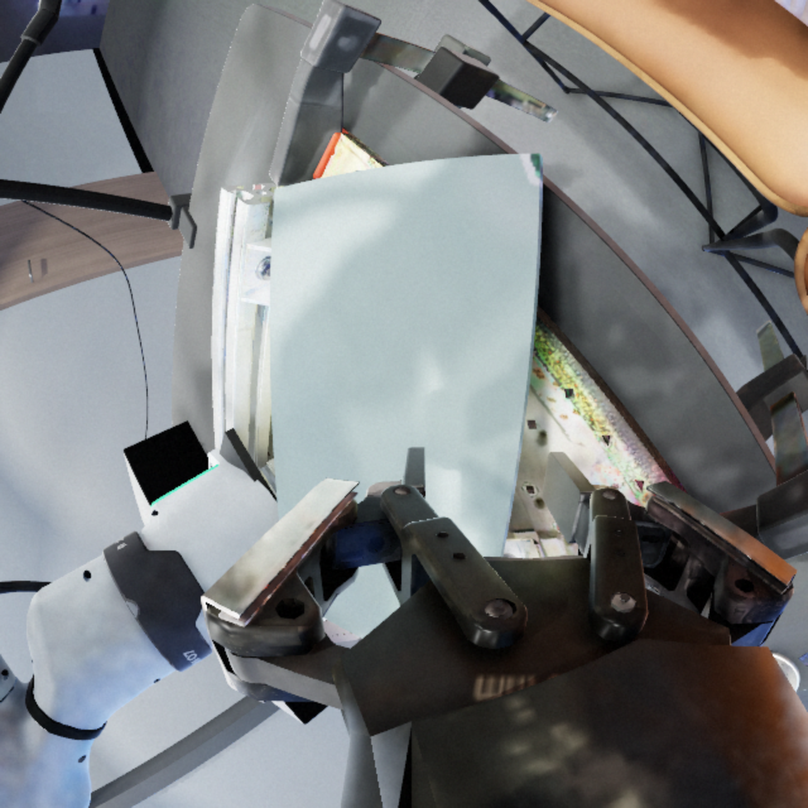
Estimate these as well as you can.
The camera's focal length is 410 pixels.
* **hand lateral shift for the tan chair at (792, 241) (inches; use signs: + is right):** +7.3
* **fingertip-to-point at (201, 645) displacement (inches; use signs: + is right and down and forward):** [-7.2, +6.6, +0.9]
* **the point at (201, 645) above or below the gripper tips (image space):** below
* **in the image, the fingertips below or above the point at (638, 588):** above
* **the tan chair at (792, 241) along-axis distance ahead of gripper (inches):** 0.8
